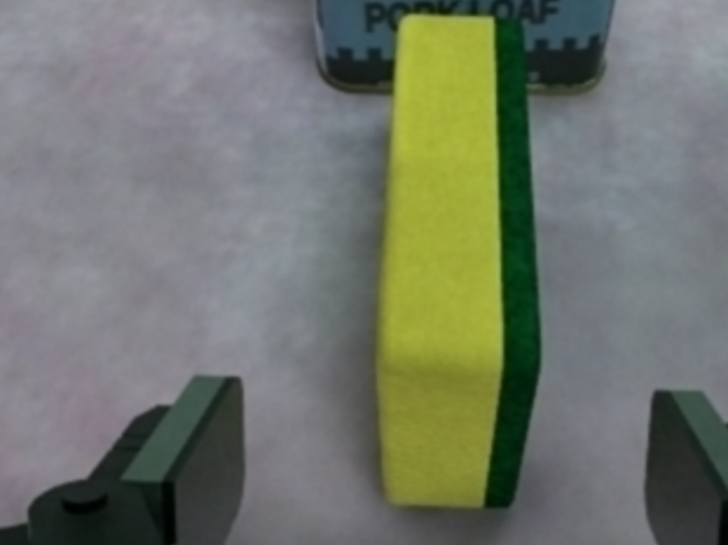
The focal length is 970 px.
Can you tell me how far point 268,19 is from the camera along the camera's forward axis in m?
0.322

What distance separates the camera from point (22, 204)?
279 mm

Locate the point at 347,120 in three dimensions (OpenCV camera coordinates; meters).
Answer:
(-0.005, -0.046, 0.293)

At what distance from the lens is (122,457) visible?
0.133 meters

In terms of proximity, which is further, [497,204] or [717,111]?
[717,111]

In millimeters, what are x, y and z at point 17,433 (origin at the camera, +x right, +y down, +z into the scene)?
(-81, 38, 236)

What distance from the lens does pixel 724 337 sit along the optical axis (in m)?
0.241

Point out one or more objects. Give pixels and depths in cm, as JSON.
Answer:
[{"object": "yellow sponge", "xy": [431, 265], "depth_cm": 17.7}]

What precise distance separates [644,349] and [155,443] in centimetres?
14.9

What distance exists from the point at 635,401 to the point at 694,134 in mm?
94

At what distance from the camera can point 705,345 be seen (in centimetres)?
24.0

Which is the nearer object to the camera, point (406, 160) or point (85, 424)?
point (406, 160)

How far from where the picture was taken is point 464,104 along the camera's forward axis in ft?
0.661

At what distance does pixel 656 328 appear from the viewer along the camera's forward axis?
24.4cm

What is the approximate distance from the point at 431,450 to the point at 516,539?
3.7 cm

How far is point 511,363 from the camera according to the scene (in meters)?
0.166

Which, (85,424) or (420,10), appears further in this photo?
(420,10)

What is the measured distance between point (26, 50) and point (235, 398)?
0.696ft
